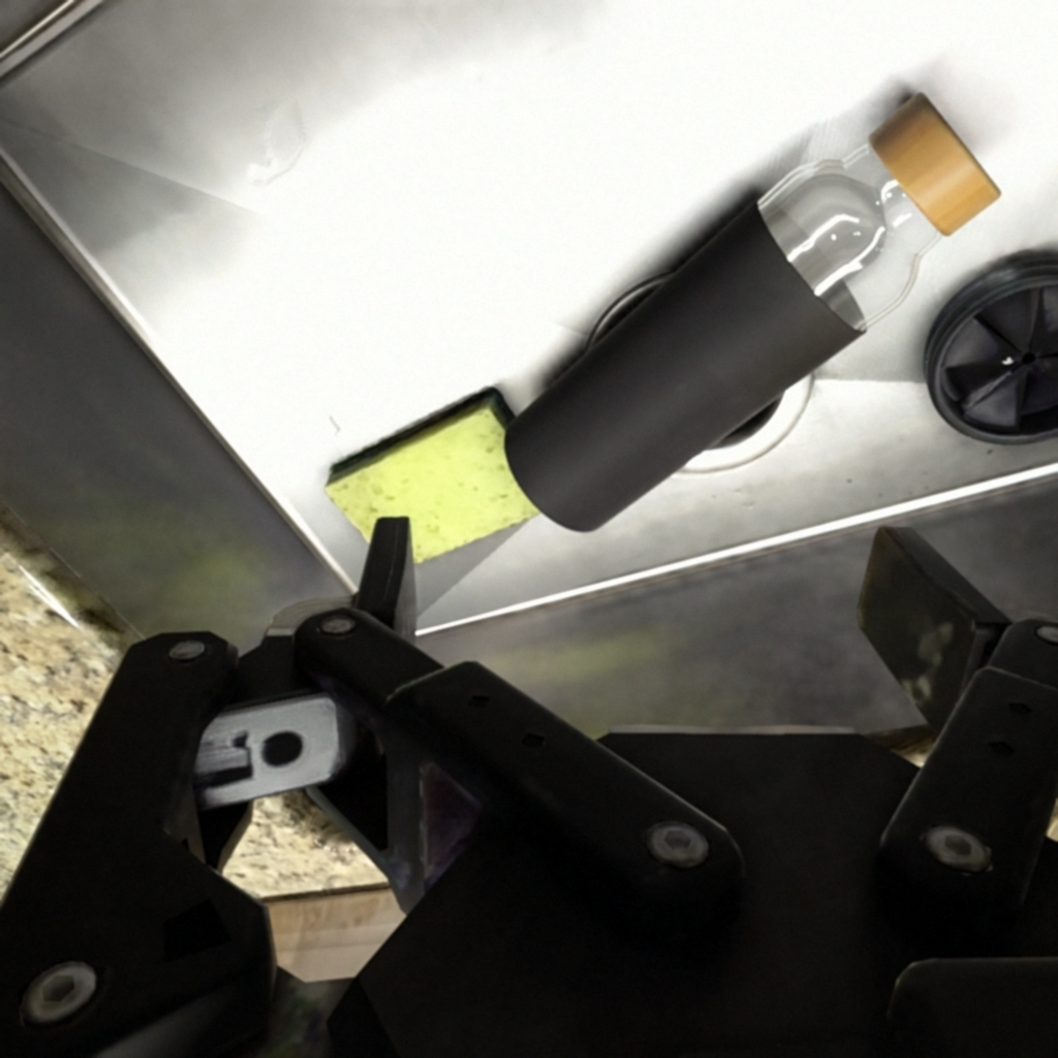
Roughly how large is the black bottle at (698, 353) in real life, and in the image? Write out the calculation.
Physical size: about 20.0 cm
Edge pixels: (522, 492), (904, 192)
Size in pixels = sqrt((904 - 522)^2 + (492 - 192)^2) = 486 px
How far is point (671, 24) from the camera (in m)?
0.34
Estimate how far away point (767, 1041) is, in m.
0.07
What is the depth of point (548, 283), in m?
0.41
